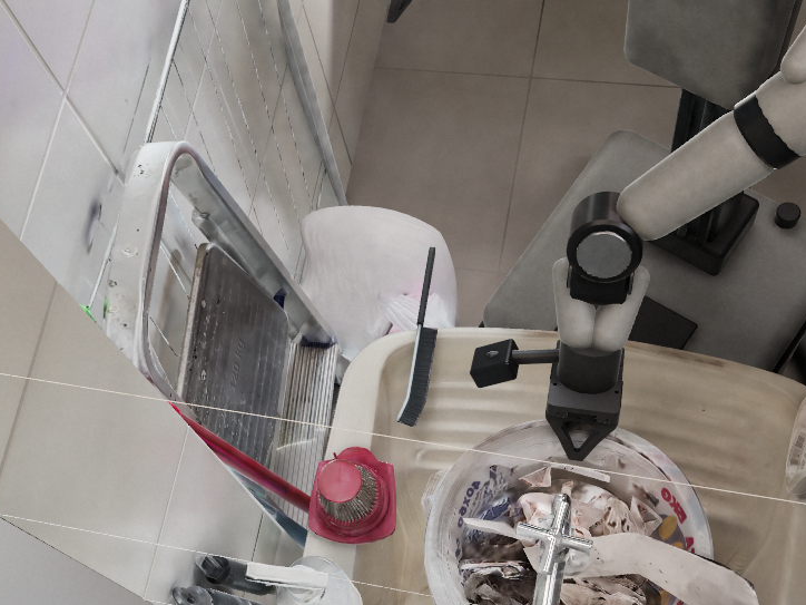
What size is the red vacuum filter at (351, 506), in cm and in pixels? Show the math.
Real size ≈ 11.4 cm
Endpoints: (351, 447), (351, 544)
Apparent size = 544 − 447 = 97 px
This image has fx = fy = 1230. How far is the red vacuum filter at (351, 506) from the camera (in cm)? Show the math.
Distance from the camera = focal length × real size / apparent size = 1230 × 11.4 / 97 = 144.6 cm
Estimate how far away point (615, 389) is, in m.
1.16
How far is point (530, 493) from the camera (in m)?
1.25
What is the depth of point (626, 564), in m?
1.17
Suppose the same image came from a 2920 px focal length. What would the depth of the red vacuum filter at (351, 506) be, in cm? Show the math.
Distance from the camera = focal length × real size / apparent size = 2920 × 11.4 / 97 = 343.2 cm
